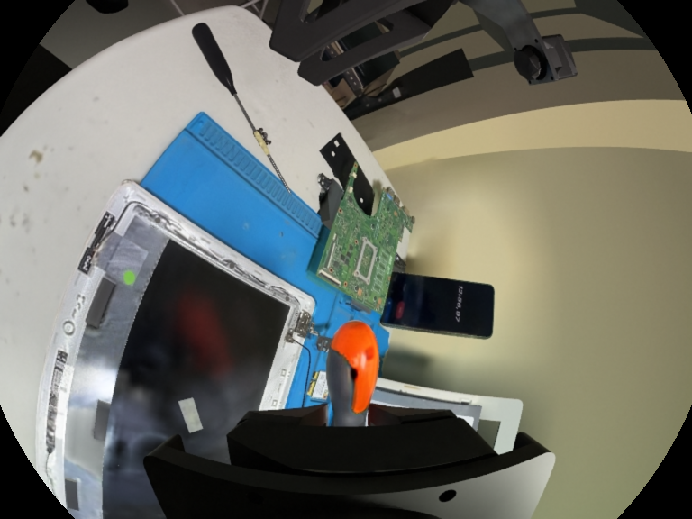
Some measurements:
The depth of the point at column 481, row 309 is 12.4 inches.
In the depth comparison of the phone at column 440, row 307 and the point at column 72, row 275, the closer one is the point at column 72, row 275.
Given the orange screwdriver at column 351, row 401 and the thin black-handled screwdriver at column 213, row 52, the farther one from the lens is the thin black-handled screwdriver.
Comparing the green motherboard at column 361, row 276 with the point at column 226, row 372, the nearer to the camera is the point at column 226, row 372.
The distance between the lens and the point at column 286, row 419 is 2.6 inches.
